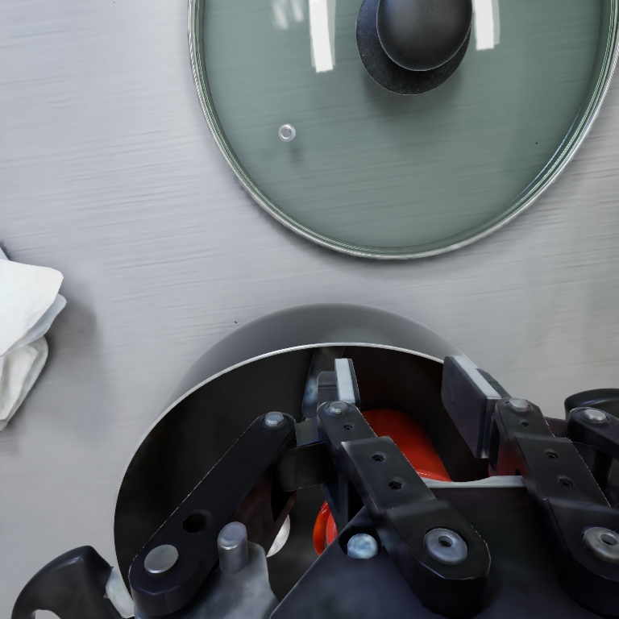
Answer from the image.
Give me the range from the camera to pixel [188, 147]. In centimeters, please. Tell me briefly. Approximately 26.3 cm.
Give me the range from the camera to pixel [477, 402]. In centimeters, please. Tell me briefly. Approximately 13.3 cm.
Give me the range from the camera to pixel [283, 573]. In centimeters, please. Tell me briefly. Approximately 33.4 cm.
